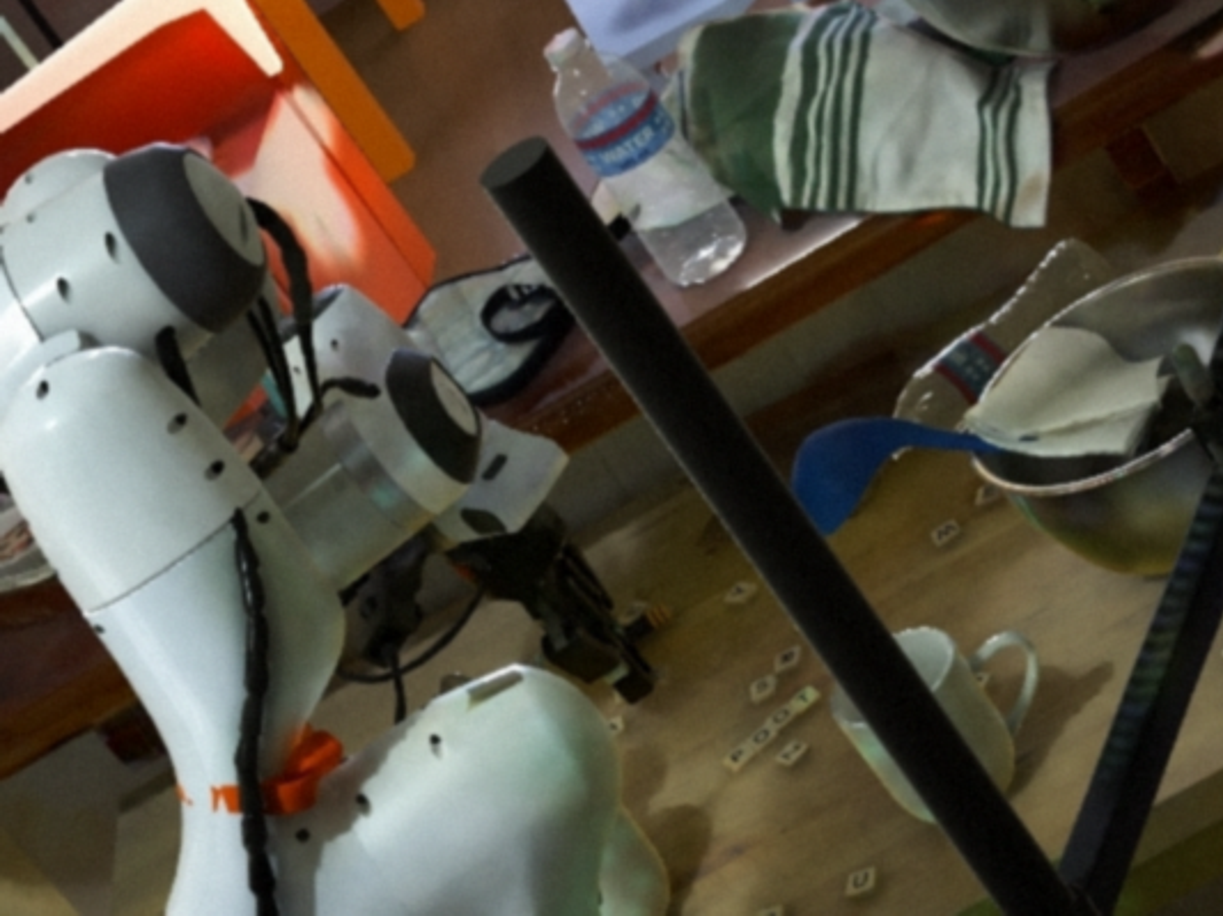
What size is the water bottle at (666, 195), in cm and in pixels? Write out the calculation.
Physical span ≈ 18.6 cm
Opposite edges: (573, 57), (719, 273)
Apparent span = √((719 − 573)² + (273 − 57)²) = 261 px
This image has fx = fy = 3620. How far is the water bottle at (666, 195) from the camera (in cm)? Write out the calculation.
Distance = focal length × physical span ÷ apparent span = 3620 × 18.6 ÷ 261 = 258.0 cm
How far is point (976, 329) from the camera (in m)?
2.52
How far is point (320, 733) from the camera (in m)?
1.80
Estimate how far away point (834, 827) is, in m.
2.23
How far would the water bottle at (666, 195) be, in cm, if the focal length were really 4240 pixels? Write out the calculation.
Distance = focal length × physical span ÷ apparent span = 4240 × 18.6 ÷ 261 = 302.2 cm
